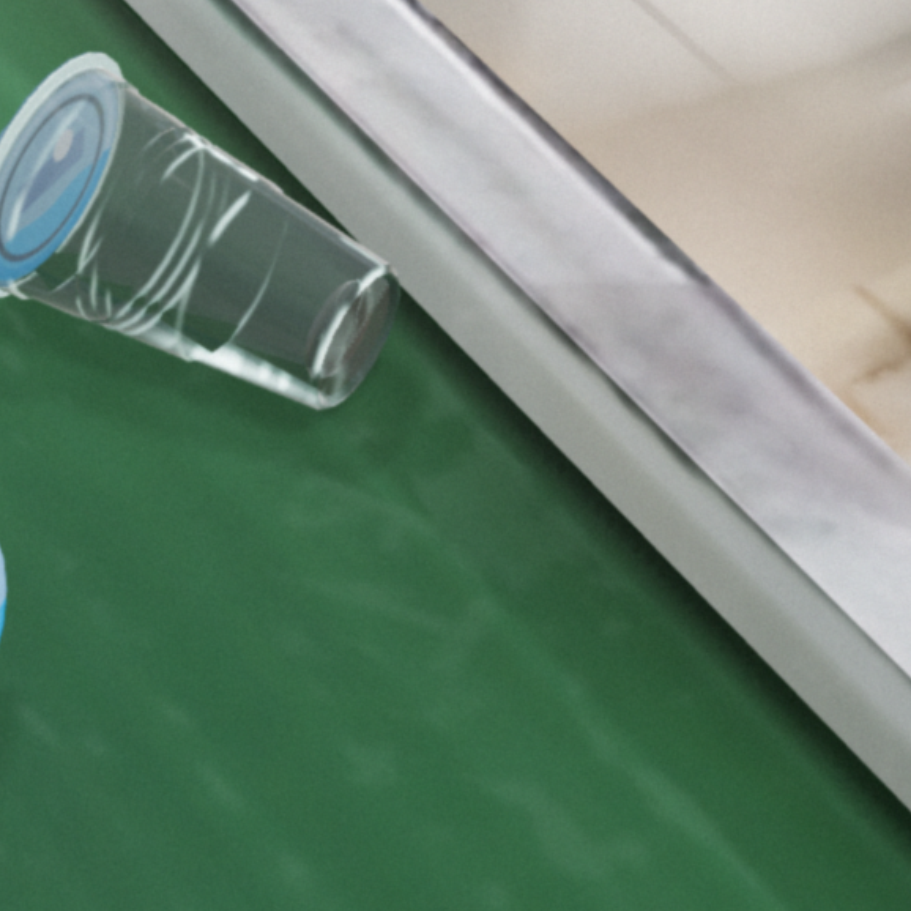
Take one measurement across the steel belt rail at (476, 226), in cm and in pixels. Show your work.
True size ≈ 5.2 cm
Opposite edges: (408, 293), (565, 140)
Apparent size = √((565 - 408)² + (293 - 140)²) = 219 px
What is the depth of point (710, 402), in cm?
96.3
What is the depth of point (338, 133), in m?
1.050
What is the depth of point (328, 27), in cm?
106.6
